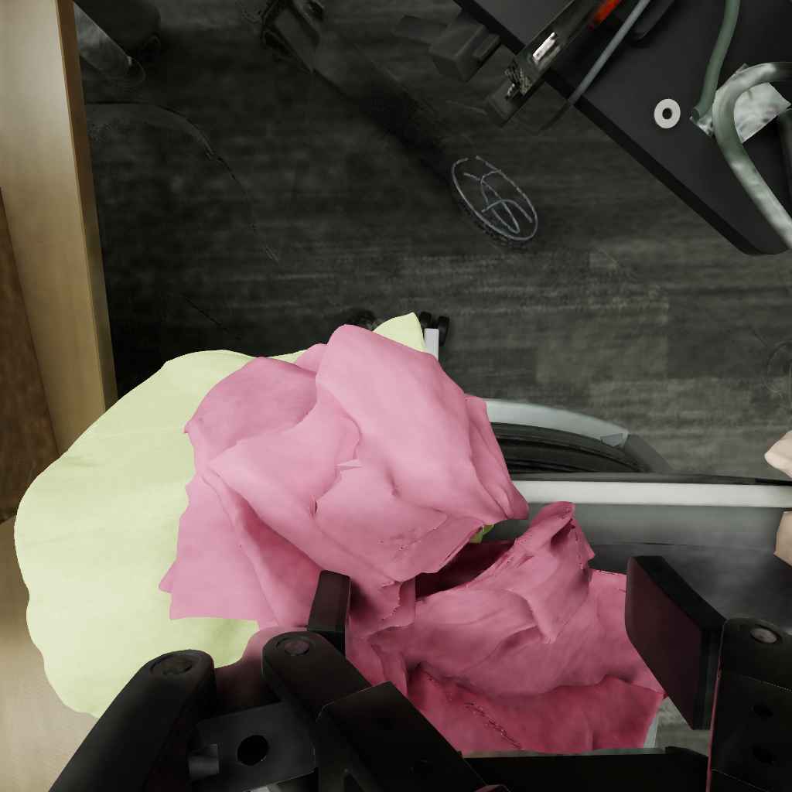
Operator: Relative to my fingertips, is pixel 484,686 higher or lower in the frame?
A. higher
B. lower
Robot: B.
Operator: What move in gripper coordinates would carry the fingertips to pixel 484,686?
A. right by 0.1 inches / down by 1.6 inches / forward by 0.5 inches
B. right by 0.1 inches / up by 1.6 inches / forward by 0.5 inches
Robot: A.
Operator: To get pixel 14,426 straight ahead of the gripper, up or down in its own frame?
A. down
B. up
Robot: A.
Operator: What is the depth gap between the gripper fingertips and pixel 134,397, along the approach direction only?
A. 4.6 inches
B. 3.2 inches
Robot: A.
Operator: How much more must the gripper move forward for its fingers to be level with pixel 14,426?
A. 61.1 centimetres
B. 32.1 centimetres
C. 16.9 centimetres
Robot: B.
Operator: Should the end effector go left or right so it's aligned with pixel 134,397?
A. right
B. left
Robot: B.
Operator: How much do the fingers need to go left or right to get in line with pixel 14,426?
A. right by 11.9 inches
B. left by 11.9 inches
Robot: B.
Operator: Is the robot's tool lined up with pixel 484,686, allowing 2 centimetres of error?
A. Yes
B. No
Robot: B.
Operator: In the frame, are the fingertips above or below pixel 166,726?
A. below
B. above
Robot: B.
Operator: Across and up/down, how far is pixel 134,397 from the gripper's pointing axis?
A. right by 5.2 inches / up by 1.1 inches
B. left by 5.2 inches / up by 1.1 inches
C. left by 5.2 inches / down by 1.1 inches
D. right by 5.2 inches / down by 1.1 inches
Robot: B.
